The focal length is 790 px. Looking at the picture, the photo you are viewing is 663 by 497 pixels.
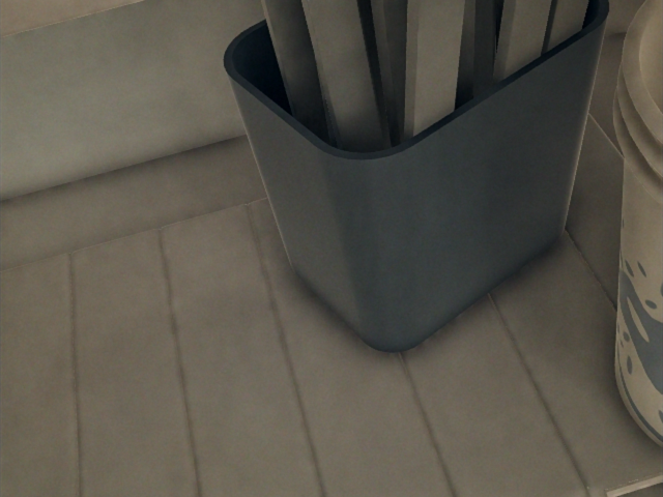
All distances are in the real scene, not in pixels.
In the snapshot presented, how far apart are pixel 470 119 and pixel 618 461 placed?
0.289 ft

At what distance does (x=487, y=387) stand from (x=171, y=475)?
8.3 centimetres

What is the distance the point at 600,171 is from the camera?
24.4 centimetres

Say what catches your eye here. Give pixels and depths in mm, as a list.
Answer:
- flat stick (435, 92): 150 mm
- dark blue container (479, 215): 189 mm

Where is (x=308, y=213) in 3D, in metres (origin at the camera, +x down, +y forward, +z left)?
(-0.008, 0.188, 0.006)

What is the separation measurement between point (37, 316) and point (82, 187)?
5.6 cm

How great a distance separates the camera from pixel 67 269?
0.248m

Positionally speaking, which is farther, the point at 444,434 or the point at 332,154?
the point at 444,434

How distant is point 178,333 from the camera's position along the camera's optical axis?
0.226 m

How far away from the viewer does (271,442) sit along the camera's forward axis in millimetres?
199

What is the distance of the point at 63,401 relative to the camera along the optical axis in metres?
0.216

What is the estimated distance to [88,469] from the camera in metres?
0.201

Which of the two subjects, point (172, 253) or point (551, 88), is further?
point (172, 253)

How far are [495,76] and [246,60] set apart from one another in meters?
0.061

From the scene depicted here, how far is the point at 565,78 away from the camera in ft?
0.574

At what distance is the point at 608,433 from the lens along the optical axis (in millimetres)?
188

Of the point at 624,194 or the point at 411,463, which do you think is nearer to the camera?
the point at 624,194

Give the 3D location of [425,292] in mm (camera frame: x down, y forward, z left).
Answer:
(11, 195, -23)
